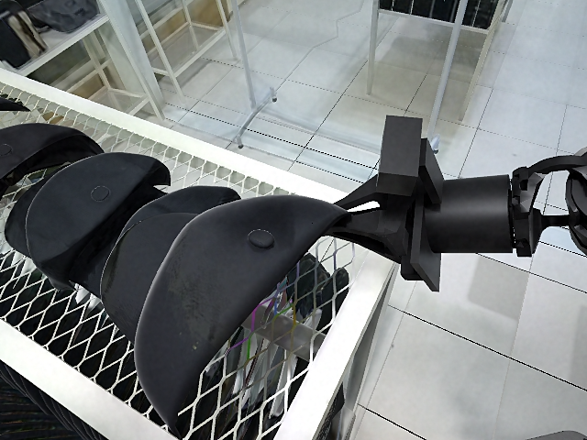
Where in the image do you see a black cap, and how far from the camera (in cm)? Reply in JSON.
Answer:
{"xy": [203, 291], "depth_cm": 22.5}

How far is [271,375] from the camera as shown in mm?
640

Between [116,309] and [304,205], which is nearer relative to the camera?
[304,205]

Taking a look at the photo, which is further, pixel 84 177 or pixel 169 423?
pixel 84 177

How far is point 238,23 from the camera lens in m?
1.91

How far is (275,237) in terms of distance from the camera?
25.7cm

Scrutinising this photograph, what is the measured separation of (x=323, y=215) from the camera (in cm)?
29.3

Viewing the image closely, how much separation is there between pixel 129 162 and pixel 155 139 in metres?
0.15

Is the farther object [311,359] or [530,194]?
[311,359]

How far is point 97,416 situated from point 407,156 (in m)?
0.40

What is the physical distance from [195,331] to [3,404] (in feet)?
2.40

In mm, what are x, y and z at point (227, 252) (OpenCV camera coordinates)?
(-39, 19, 239)

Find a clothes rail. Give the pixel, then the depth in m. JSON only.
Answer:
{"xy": [236, 12], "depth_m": 1.863}

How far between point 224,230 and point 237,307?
0.05 meters

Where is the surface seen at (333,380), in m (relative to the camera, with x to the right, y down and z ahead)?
(0.041, 0.166, 0.419)

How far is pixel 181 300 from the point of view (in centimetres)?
22.3

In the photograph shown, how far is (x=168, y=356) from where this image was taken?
217mm

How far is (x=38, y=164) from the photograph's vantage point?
61.6 centimetres

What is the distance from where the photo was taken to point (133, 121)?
27.41 inches
